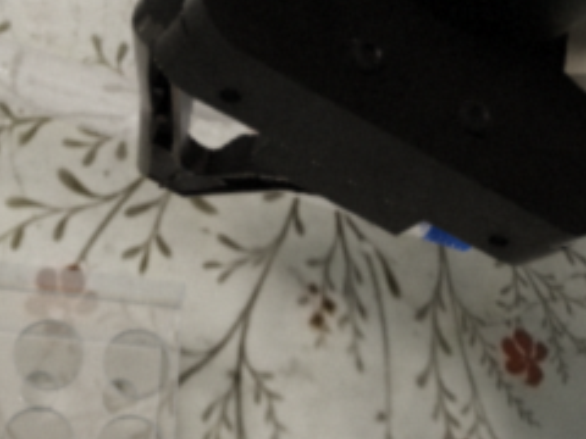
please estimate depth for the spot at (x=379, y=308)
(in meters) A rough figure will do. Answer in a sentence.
The camera's distance to the spot at (x=379, y=308) comes out to 0.29 metres.
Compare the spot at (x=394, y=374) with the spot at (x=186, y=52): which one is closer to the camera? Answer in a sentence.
Between the spot at (x=394, y=374) and the spot at (x=186, y=52), the one closer to the camera is the spot at (x=186, y=52).
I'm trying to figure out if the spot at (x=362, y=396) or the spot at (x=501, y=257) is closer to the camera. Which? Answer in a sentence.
Checking the spot at (x=362, y=396) against the spot at (x=501, y=257), the one with less depth is the spot at (x=501, y=257).
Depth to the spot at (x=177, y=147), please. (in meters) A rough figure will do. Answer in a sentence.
The distance between the lens and the spot at (x=177, y=147) is 0.21 metres.
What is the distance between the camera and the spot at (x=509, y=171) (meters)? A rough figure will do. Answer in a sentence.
The distance from the camera to the spot at (x=509, y=171) is 0.14 metres.
